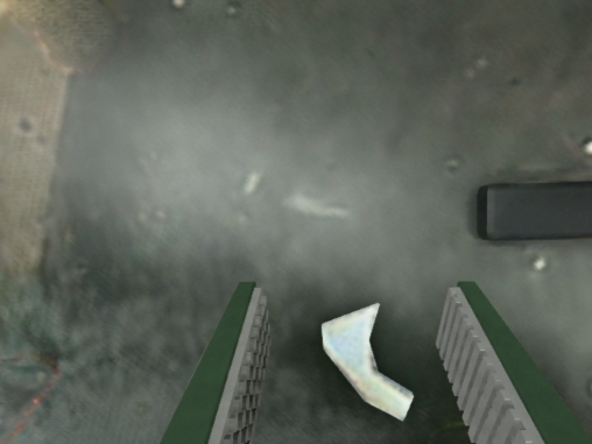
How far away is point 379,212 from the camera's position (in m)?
0.141

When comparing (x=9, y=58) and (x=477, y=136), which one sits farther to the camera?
(x=9, y=58)

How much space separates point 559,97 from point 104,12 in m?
0.182

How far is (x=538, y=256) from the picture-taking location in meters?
0.133

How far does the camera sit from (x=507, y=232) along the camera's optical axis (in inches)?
4.84

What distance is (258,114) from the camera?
0.148 m

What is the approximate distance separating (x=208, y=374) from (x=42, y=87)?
0.149 m

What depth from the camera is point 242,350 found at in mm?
75

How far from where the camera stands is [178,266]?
0.151 m

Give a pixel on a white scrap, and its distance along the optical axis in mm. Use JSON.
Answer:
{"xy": [356, 345], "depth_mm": 136}

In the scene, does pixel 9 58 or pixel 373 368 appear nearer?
pixel 373 368

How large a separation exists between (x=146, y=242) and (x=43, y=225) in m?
0.044

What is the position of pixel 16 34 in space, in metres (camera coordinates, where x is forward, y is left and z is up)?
(0.161, 0.109, 0.072)

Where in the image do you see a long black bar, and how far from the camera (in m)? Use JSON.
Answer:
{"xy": [526, 219], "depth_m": 0.122}

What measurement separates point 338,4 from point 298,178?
68 millimetres

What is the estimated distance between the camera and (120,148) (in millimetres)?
155

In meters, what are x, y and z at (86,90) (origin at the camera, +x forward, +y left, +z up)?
(0.157, 0.083, 0.051)

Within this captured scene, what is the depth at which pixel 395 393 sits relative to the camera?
5.26 inches
